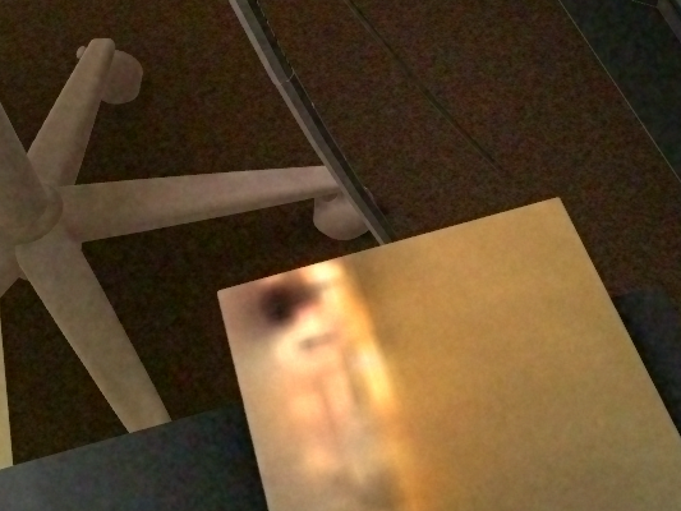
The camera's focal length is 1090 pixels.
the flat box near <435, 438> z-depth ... 11.9 inches
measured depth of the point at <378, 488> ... 11.6 inches
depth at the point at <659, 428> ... 11.7 inches
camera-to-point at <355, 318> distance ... 12.9 inches
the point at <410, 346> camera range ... 12.6 inches
